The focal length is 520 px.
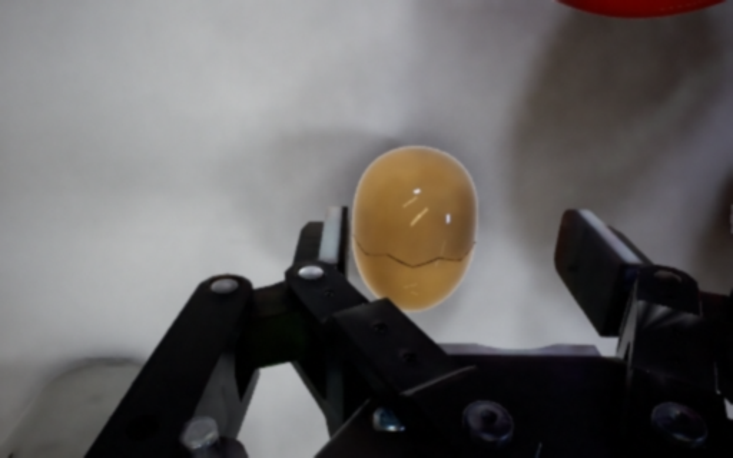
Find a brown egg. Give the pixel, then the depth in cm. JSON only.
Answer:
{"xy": [418, 198], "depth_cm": 16.1}

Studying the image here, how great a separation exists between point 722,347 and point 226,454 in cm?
10.6

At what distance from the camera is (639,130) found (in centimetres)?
19.8

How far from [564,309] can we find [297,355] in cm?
15.6

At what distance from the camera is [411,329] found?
0.295 ft

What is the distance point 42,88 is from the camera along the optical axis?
182 mm

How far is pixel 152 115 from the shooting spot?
0.19 meters

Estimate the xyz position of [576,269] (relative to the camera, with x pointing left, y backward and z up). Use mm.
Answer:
(-60, -149, -12)

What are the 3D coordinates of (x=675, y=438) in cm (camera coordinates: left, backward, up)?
(-4.0, -6.6, -2.7)

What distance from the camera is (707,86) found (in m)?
0.19

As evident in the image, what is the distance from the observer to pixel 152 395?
0.268ft

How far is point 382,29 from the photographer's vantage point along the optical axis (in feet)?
0.58

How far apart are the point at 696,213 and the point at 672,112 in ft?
0.16

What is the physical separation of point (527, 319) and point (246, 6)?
0.17 meters

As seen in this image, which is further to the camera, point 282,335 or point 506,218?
point 506,218

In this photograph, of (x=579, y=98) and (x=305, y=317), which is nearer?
(x=305, y=317)

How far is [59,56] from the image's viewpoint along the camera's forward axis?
178mm

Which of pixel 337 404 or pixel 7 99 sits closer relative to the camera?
pixel 337 404
